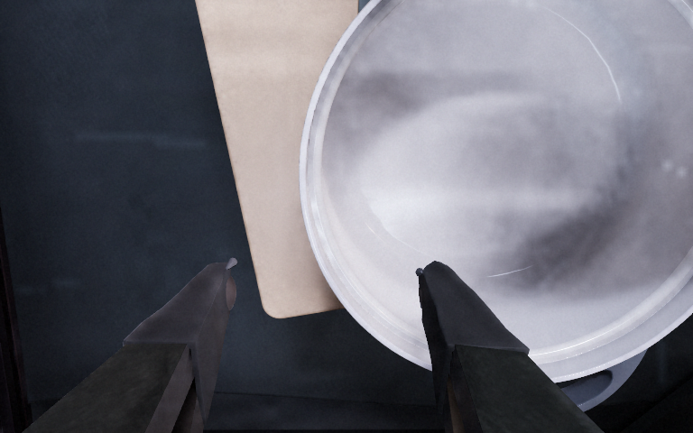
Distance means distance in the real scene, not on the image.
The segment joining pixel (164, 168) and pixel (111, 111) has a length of 3.8 cm.
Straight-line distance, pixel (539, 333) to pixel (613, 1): 9.7 cm.
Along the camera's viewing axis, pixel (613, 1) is 17.3 cm out.
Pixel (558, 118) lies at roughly 19.9 cm from the camera.
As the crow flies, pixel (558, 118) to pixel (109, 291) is 24.9 cm.
